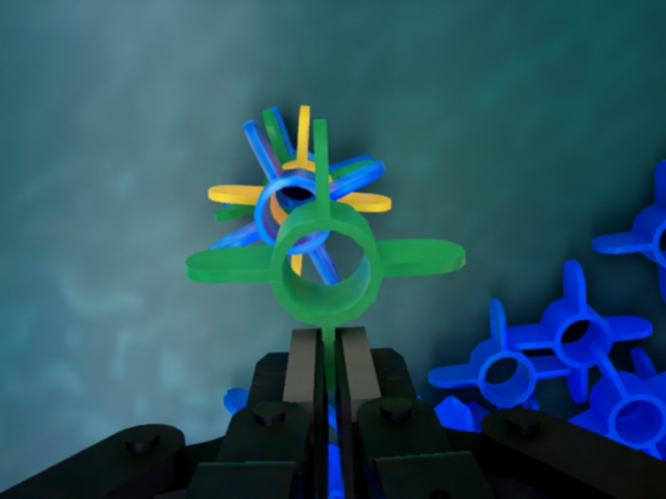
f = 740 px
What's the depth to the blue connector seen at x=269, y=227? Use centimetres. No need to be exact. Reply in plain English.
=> Measured from the camera, the blue connector seen at x=269, y=227 is 21 centimetres away.
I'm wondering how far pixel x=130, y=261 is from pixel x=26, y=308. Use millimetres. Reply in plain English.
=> Measured point to point, pixel x=26, y=308 and pixel x=130, y=261 are 46 millimetres apart.
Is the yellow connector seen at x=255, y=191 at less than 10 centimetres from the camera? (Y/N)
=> N
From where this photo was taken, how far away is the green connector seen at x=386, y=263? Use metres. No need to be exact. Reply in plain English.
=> The green connector seen at x=386, y=263 lies at roughly 0.14 metres from the camera.
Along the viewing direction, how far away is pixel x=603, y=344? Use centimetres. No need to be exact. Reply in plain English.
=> Measured from the camera, pixel x=603, y=344 is 27 centimetres away.
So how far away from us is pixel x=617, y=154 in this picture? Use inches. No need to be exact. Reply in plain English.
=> The camera is separated from pixel x=617, y=154 by 11 inches.
